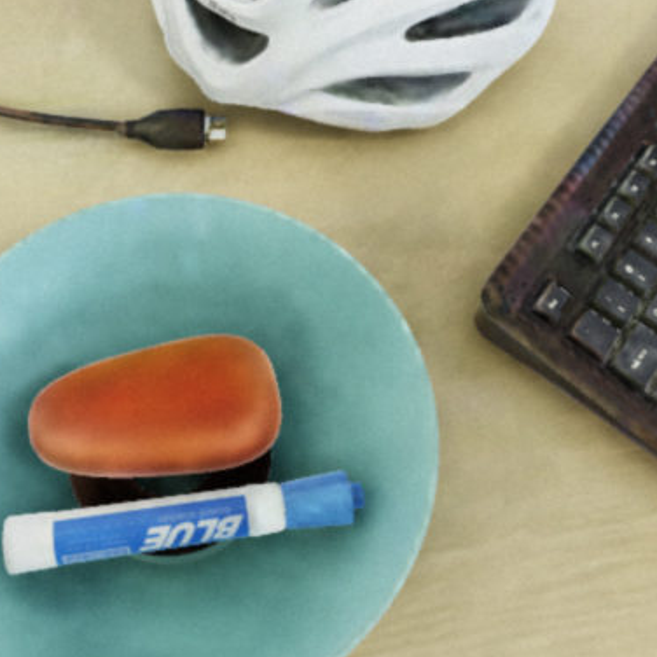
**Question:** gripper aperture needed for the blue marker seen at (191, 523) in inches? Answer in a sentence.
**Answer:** The true width of the blue marker seen at (191, 523) is 0.6 inches.

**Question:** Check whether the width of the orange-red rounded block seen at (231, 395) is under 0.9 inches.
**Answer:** No.

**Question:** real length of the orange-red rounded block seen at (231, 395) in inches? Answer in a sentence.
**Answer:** Based on the photo, the length of the orange-red rounded block seen at (231, 395) is estimated at 3.4 inches.

